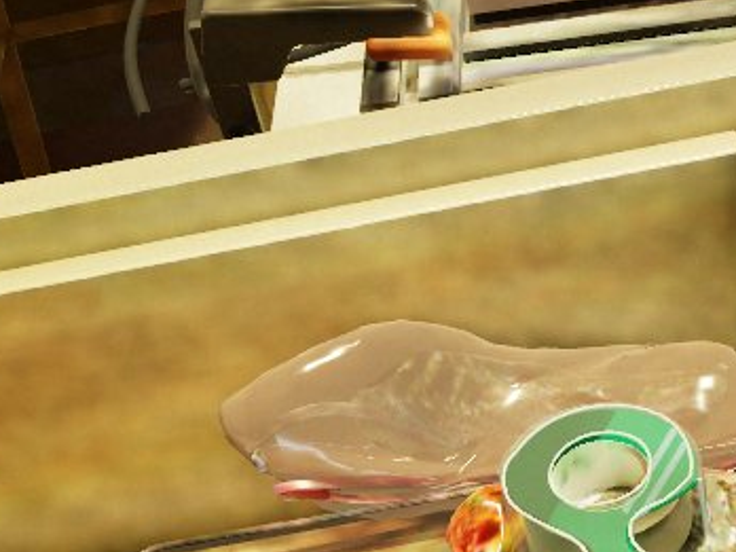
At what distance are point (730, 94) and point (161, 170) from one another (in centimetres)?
19.0

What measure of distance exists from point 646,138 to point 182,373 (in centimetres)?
18.0

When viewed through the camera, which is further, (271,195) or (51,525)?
(51,525)

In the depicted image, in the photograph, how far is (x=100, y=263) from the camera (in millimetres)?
628

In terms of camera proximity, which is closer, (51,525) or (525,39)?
(51,525)

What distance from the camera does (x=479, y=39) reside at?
0.77 meters

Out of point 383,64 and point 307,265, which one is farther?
point 383,64

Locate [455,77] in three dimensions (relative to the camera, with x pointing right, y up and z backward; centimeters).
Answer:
(3.5, 8.0, -75.1)

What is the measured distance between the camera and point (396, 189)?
625 millimetres

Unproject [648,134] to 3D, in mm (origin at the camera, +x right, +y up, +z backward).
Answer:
(93, 47, -617)

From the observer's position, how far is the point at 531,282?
0.64 metres

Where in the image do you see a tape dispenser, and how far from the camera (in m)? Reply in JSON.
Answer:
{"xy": [641, 445], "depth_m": 0.581}

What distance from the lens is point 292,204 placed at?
627 mm

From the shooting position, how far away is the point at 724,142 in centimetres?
61.3

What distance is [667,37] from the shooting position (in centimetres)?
74.2

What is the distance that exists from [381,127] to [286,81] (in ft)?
0.77

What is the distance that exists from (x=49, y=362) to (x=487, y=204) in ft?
0.53

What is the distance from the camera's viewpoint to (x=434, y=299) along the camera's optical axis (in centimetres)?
64.0
